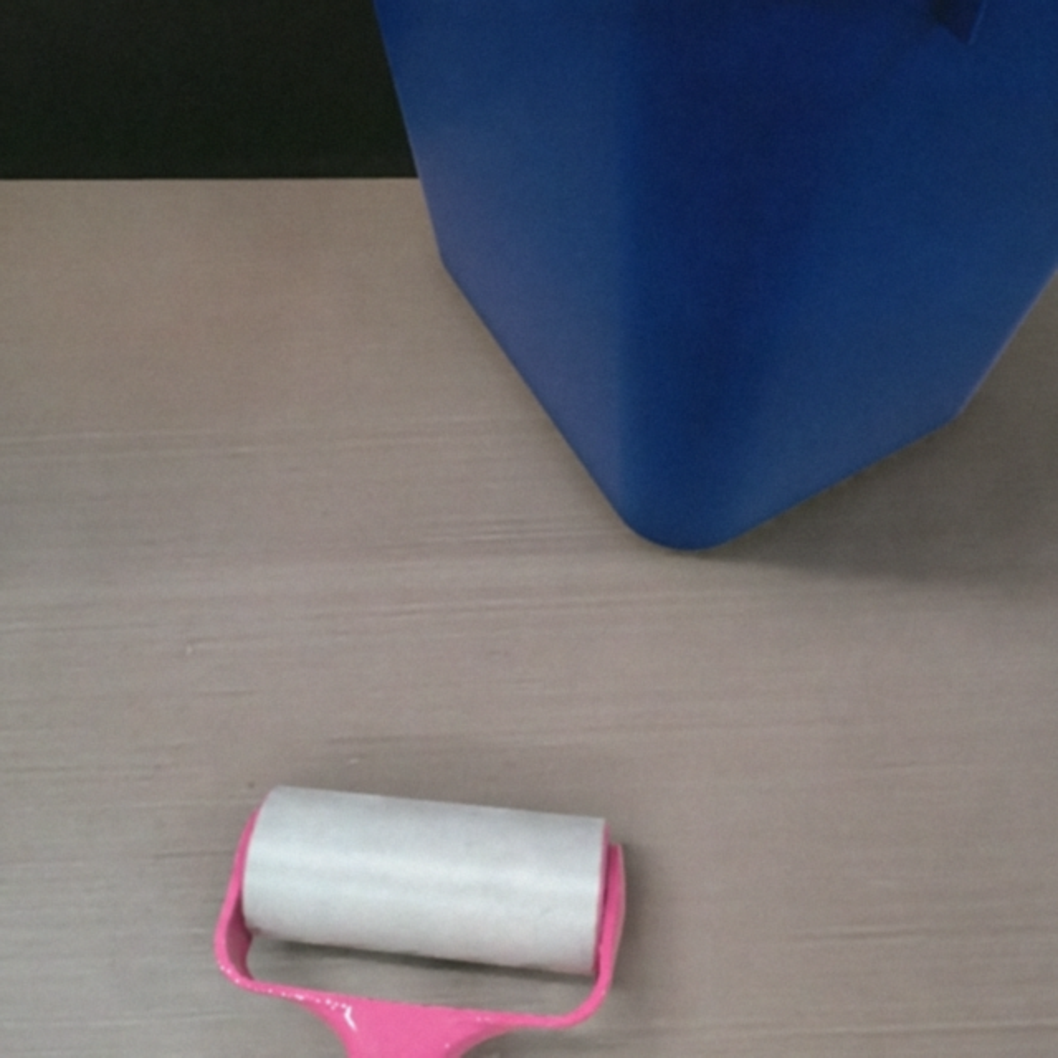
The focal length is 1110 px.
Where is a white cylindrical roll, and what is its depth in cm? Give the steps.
Location: (445, 860)
Opposite edges: (243, 860), (603, 897)
Size in pixels = sqrt((603 - 243)**2 + (897 - 860)**2) = 362 px
Real size ~ 10.0 cm
Distance from the camera = focal length * real size / size in pixels = 1110 * 10.0 / 362 = 30.7 cm
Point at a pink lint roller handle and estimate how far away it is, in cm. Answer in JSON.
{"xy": [462, 1032], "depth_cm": 28.5}
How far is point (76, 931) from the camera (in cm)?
34.2
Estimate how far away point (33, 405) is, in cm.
43.9
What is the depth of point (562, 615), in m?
0.385
